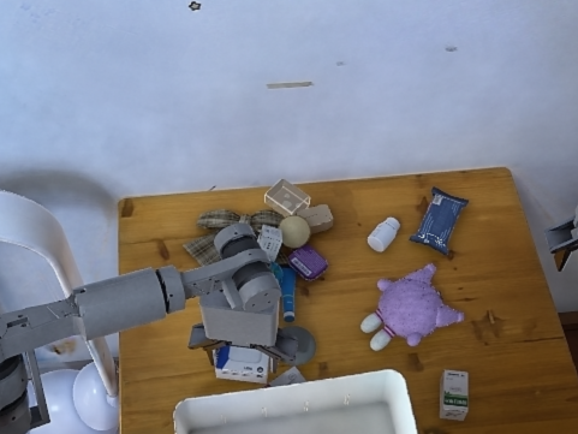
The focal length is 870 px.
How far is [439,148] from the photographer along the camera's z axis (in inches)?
56.65

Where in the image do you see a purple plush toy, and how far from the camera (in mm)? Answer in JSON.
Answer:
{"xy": [400, 315], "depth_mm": 1277}

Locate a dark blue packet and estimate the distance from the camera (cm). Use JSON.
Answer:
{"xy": [438, 223], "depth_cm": 139.6}

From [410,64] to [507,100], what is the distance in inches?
7.65

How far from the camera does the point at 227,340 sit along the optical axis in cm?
116.2

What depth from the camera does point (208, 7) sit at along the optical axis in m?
1.134

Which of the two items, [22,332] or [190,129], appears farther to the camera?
[190,129]

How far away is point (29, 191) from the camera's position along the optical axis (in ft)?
4.624

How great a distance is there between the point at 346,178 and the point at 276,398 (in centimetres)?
44.1

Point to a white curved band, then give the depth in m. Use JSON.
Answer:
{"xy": [6, 210], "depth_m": 1.092}

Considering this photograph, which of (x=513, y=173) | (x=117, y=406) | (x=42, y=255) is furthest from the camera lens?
(x=117, y=406)

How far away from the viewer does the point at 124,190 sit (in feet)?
4.709

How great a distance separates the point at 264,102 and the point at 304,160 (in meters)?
0.161

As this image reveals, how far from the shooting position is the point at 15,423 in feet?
2.947

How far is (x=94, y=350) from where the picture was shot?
141.3 cm

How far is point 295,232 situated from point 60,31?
46.7 centimetres

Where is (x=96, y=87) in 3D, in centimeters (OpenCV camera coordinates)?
(-27.0, -18.3, 123.1)

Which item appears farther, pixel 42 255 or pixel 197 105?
pixel 197 105

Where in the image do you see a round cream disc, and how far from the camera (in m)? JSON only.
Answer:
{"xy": [293, 230], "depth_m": 1.373}

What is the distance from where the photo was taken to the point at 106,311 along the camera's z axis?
888mm

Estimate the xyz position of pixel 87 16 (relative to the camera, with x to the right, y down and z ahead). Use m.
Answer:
(-0.259, -0.258, 1.124)
